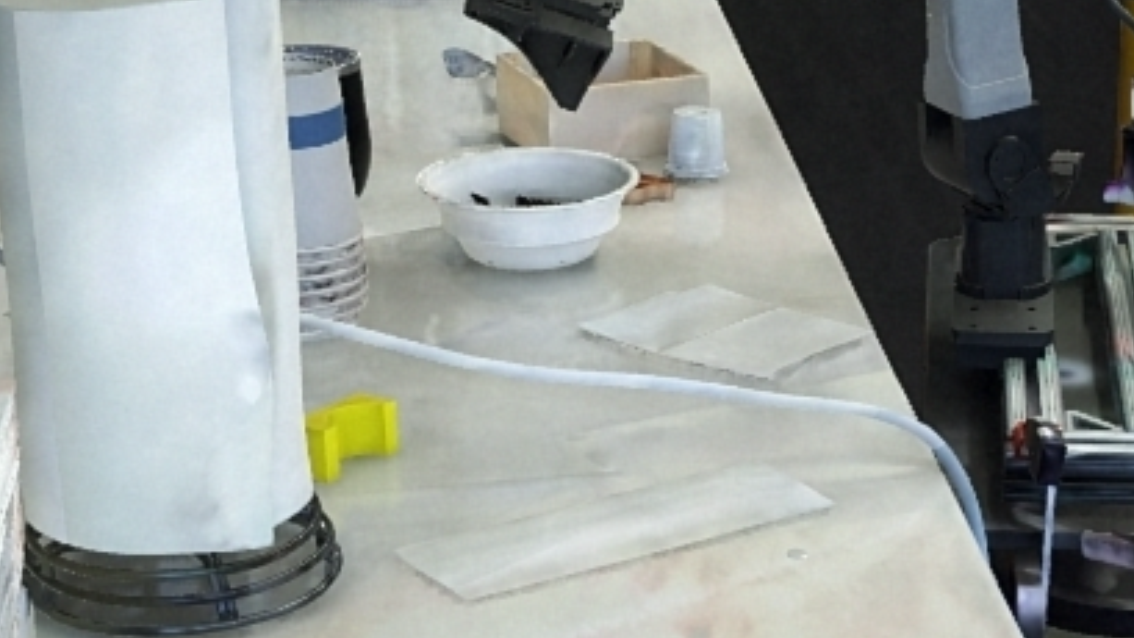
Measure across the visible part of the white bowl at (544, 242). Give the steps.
True span ≈ 12.3 cm
Edge pixels: (438, 208), (617, 208)
Span in the image = 617 - 438 = 179 px
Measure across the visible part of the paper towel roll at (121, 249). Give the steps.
True span ≈ 14.4 cm
Edge pixels: (3, 258), (296, 237)
Span in the image = √((296 - 3)² + (258 - 237)²) = 294 px
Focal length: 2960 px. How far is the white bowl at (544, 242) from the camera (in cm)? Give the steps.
Depth = focal length × true span / span in the image = 2960 × 12.3 / 179 = 203.4 cm
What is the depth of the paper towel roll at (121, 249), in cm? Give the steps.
Depth = focal length × true span / span in the image = 2960 × 14.4 / 294 = 145.0 cm
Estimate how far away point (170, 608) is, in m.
1.531
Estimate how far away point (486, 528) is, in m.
1.618
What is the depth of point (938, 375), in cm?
211.8
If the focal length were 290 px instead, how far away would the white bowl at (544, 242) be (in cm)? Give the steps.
Depth = focal length × true span / span in the image = 290 × 12.3 / 179 = 19.9 cm
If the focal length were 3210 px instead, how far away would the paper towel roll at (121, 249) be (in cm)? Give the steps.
Depth = focal length × true span / span in the image = 3210 × 14.4 / 294 = 157.2 cm
